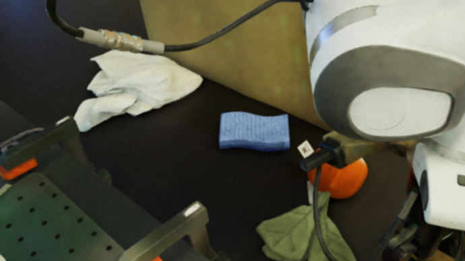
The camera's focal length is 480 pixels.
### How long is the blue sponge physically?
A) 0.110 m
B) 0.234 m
A

